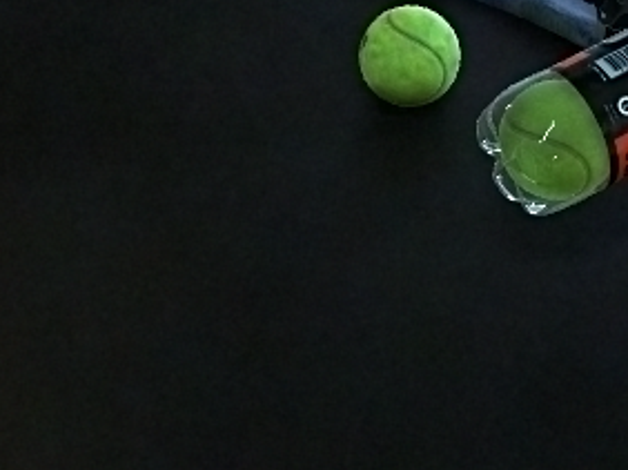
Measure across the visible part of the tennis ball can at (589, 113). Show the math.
Physical size ≈ 7.3 cm
Endpoints: (564, 60), (622, 180)
Apparent size = √((622 − 564)² + (180 − 60)²) = 133 px
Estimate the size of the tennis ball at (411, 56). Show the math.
Physical size ≈ 6.6 cm
Endpoints: (359, 56), (460, 56)
Apparent size = 460 − 359 = 101 px
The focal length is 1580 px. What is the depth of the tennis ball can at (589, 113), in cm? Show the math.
Distance = focal length × physical size ÷ apparent size = 1580 × 7.3 ÷ 133 = 86.7 cm
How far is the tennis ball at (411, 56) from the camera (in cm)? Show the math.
Distance = focal length × physical size ÷ apparent size = 1580 × 6.6 ÷ 101 = 103.2 cm
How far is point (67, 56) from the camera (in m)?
1.112
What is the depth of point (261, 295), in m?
0.896
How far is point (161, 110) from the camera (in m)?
1.054
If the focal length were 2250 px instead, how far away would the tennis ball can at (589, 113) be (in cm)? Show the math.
Distance = focal length × physical size ÷ apparent size = 2250 × 7.3 ÷ 133 = 123.5 cm
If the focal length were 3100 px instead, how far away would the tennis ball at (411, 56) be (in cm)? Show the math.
Distance = focal length × physical size ÷ apparent size = 3100 × 6.6 ÷ 101 = 202.6 cm
